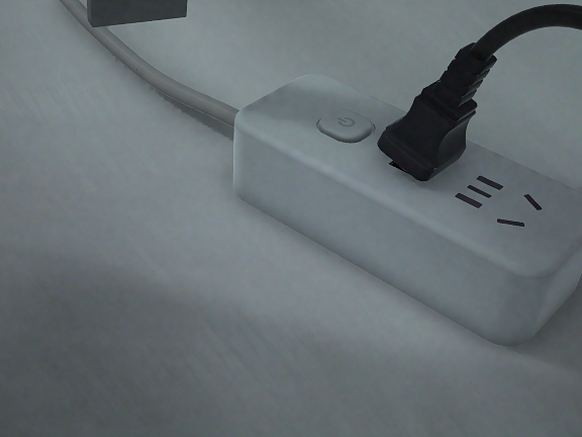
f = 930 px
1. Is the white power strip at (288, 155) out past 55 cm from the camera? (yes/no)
no
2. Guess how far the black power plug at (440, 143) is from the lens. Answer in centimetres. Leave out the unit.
27.8
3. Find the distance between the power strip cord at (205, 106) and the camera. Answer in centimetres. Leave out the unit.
34.9
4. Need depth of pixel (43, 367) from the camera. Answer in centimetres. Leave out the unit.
25.6
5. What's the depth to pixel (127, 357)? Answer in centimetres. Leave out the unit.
26.1
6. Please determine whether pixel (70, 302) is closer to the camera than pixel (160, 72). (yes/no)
yes
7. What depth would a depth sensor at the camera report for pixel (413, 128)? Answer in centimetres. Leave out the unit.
28.0
